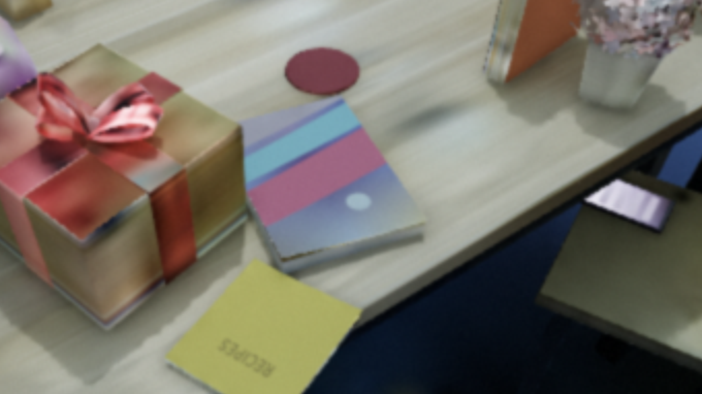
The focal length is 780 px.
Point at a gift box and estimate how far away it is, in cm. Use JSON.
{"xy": [102, 155], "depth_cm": 68.4}
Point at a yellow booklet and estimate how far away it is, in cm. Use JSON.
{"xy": [275, 331], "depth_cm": 70.5}
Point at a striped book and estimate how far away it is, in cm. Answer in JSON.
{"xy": [314, 207], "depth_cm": 77.9}
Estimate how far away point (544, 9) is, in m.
0.87
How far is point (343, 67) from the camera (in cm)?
94.2
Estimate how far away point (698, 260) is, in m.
1.12
